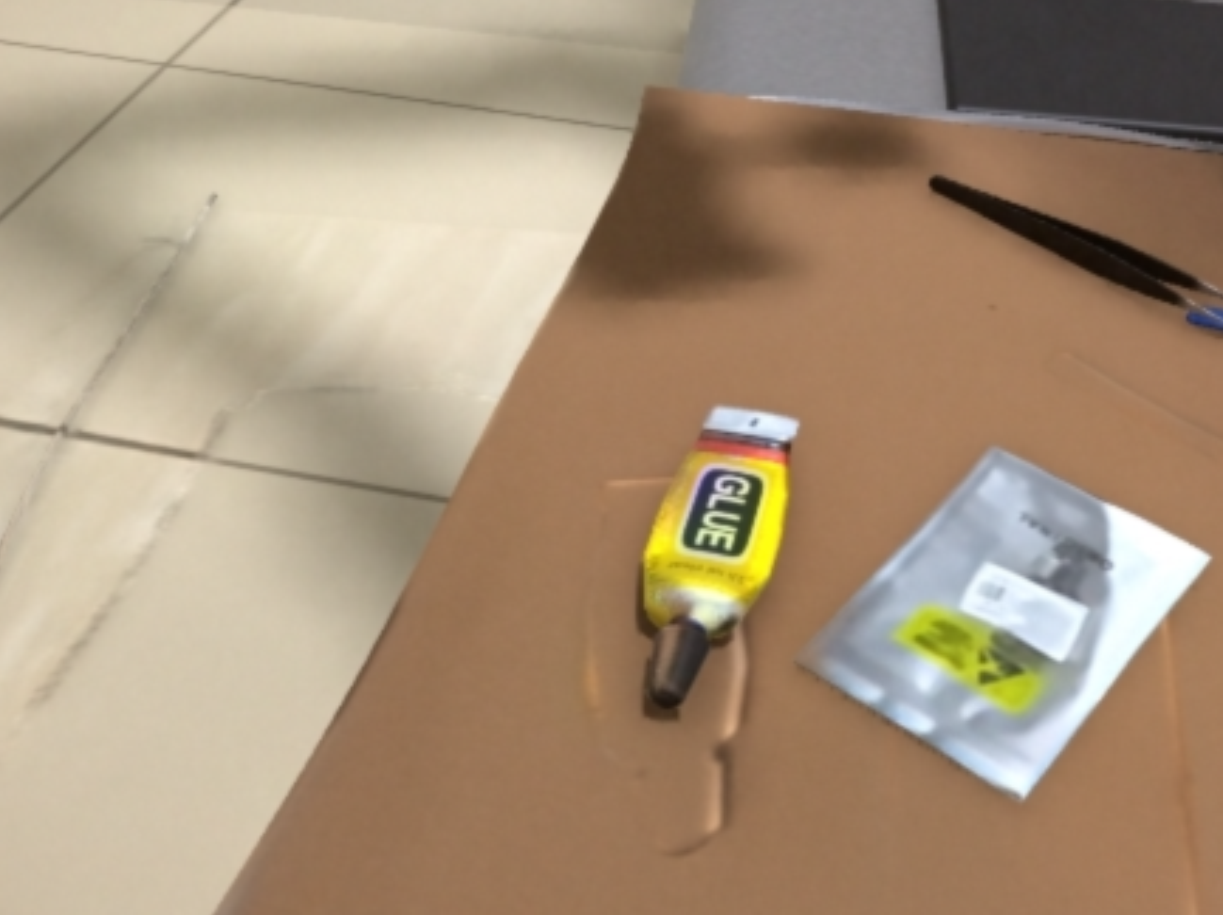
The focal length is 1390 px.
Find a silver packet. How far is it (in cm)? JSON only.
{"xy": [950, 642], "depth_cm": 33.8}
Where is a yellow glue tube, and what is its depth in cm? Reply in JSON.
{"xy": [704, 518], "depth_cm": 36.1}
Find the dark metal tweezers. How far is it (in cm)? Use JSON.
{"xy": [1122, 264], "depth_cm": 45.6}
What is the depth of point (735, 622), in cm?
33.5
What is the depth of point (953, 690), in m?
0.33
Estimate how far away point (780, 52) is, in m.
0.71
